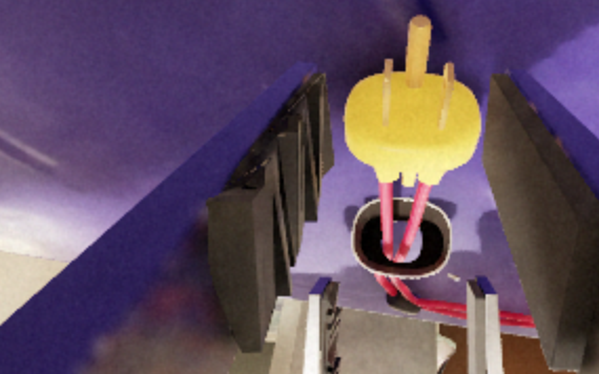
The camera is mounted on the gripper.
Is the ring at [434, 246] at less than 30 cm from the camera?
yes
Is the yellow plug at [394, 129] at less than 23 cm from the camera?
yes
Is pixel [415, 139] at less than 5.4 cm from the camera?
no
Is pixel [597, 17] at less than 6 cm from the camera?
no
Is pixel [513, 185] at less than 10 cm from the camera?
yes
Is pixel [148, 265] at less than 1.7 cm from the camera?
no
